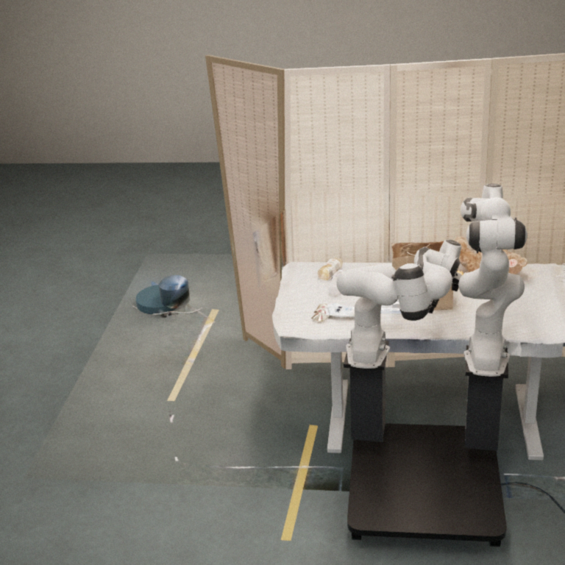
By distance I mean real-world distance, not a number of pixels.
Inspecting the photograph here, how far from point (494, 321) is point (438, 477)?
80.3cm

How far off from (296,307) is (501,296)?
3.413ft

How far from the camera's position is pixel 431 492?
389.1cm

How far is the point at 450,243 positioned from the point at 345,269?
2.855ft

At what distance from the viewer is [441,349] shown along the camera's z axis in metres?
3.936

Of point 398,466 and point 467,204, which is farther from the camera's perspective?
point 398,466

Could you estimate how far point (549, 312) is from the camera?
405.9 centimetres

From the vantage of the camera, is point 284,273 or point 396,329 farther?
point 284,273

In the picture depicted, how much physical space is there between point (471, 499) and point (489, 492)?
0.314 ft

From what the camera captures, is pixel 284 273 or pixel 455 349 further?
pixel 284 273

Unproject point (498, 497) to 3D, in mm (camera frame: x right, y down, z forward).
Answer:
(924, 921, 3841)

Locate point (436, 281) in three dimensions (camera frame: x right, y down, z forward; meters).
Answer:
(0.584, -0.004, 3.397)

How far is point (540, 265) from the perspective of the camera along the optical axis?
4.449 m

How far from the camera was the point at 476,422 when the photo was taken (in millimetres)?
3853

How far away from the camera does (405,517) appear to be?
3.766 metres

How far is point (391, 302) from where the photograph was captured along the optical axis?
3.426 meters

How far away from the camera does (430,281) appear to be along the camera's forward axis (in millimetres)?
3404
